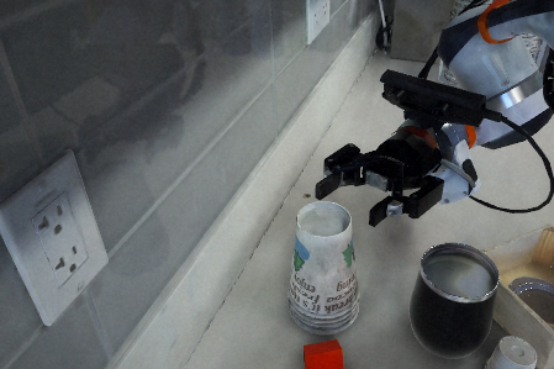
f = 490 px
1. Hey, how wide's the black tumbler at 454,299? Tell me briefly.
That'd be about 3.3 in.
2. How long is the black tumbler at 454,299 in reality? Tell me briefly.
I'd guess 4.9 in.
